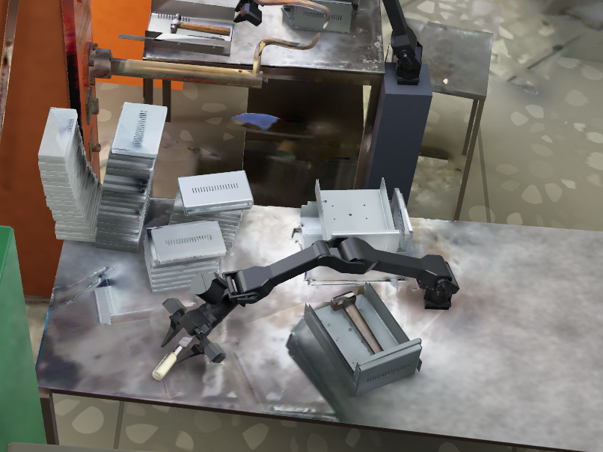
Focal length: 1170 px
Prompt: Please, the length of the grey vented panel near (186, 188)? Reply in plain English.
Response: Lengthwise, the grey vented panel near (186, 188) comes in at around 0.17 metres.

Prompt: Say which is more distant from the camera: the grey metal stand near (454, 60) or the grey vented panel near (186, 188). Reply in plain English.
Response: Of the pair the grey metal stand near (454, 60) and the grey vented panel near (186, 188), the one farther out is the grey metal stand.

